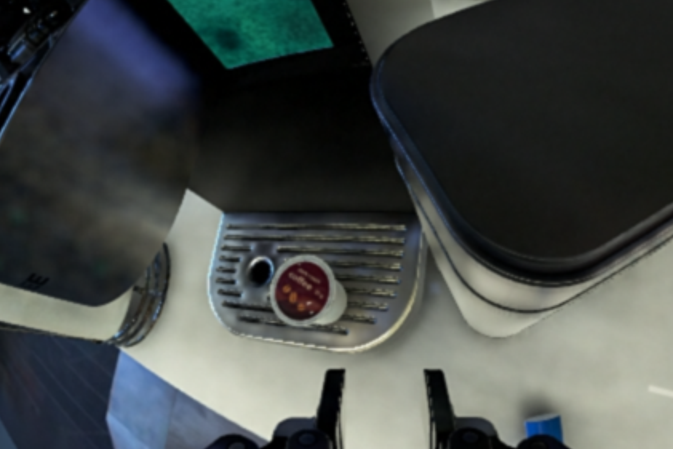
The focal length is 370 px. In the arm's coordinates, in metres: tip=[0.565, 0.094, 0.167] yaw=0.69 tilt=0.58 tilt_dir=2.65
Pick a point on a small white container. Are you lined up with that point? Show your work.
Small white container: at (307, 286)
Where the gripper would land: (433, 378)
Offset right in the image: about -0.075 m
Offset up in the image: about 0.065 m
Image right, in the arm's axes = (cos(yaw), sin(yaw)) = (cos(0.69), sin(0.69)) = (0.771, 0.637)
Image up, in the arm's axes = (-sin(yaw), cos(yaw)) = (-0.637, 0.771)
Move = offset right * image right + offset up * image up = -0.075 * (0.771, 0.637) + 0.065 * (-0.637, 0.771) = (-0.099, 0.002) m
New position = tip + move = (0.565, 0.094) + (-0.099, 0.002) = (0.466, 0.096) m
Distance to move = sqrt((-0.099)^2 + 0.002^2) = 0.099 m
Lined up (within 0.02 m)? 0.099 >= 0.02, so no
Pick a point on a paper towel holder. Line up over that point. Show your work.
Paper towel holder: at (163, 298)
Where the gripper would land: (433, 378)
Offset right in the image: about -0.310 m
Offset up in the image: about 0.083 m
Image right, in the arm's axes = (cos(yaw), sin(yaw)) = (cos(0.69), sin(0.69)) = (0.771, 0.637)
Image up, in the arm's axes = (-sin(yaw), cos(yaw)) = (-0.637, 0.771)
Move = offset right * image right + offset up * image up = -0.310 * (0.771, 0.637) + 0.083 * (-0.637, 0.771) = (-0.292, -0.133) m
New position = tip + move = (0.565, 0.094) + (-0.292, -0.133) = (0.273, -0.039) m
Distance to move = sqrt((-0.292)^2 + (-0.133)^2) = 0.321 m
Already lined up (within 0.02 m)? 0.321 >= 0.02, so no
